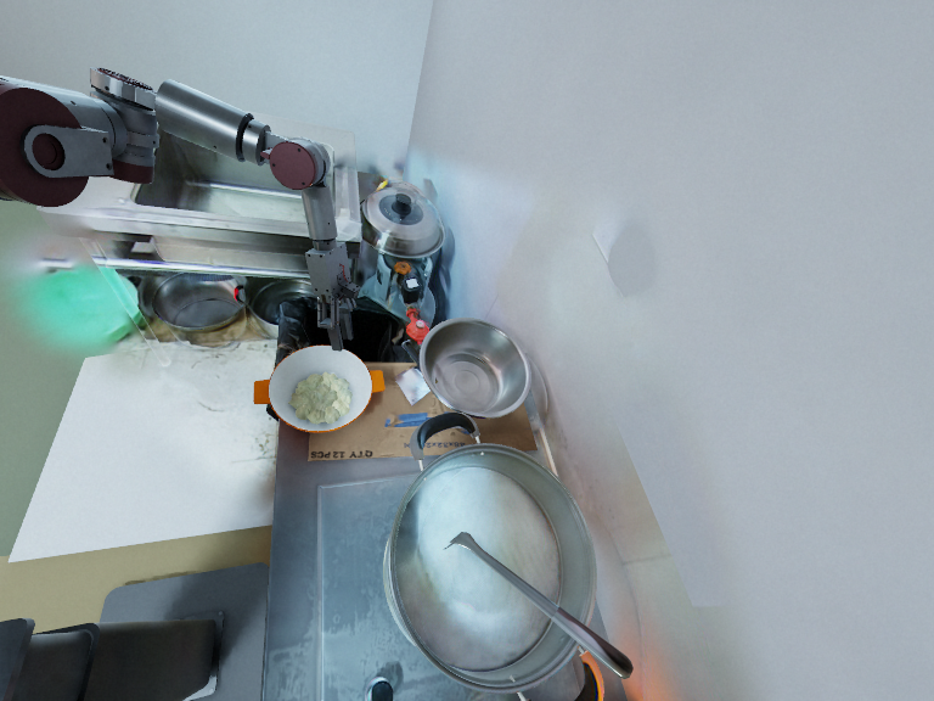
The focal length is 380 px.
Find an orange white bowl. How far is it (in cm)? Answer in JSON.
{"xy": [279, 379], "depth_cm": 78.5}
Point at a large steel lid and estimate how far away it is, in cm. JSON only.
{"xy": [405, 208], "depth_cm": 131.4}
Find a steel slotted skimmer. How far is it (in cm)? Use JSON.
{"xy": [570, 624], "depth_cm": 49.2}
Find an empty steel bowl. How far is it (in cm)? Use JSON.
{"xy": [491, 368], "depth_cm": 100.4}
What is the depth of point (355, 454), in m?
0.789
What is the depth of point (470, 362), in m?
1.004
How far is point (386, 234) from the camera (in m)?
1.279
